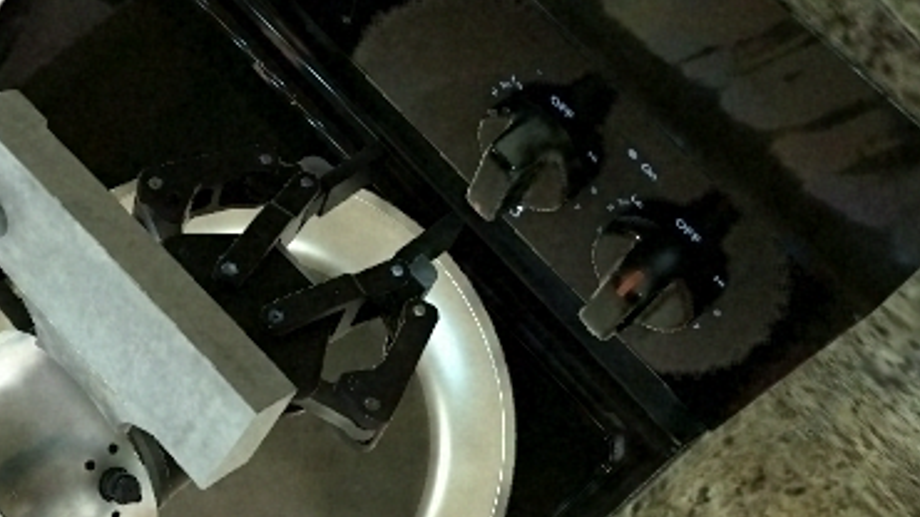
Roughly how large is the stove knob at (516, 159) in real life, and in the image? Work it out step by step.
Actual span ≈ 4.0 cm
Opposite edges: (483, 159), (578, 159)
Apparent span = 578 − 483 = 95 px
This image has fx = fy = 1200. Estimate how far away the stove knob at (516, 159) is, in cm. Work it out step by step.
Depth = focal length × actual span ÷ apparent span = 1200 × 4.0 ÷ 95 = 50.5 cm
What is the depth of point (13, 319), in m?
0.433
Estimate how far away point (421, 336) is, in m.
0.457
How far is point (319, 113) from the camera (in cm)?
77.1
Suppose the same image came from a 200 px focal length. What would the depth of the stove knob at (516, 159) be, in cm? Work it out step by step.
Depth = focal length × actual span ÷ apparent span = 200 × 4.0 ÷ 95 = 8.4 cm
